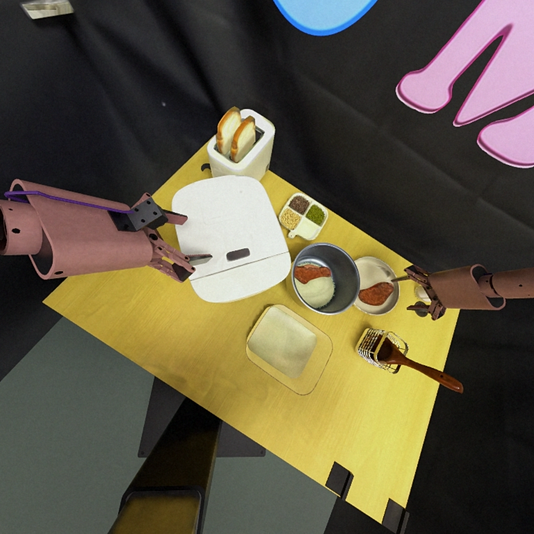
### the white divided dish, width
approx. 0.16 m

### What's the actual width across the clear box?
approx. 0.21 m

### What is the Euclidean distance between the reddish brown steak at <379, 290> and the clear box at <296, 386>?
approx. 0.43 m

### gripper aperture needed for the reddish brown steak at <379, 290>?
approx. 0.07 m

### Estimate how far from the lens the clear box is.
approx. 0.45 m

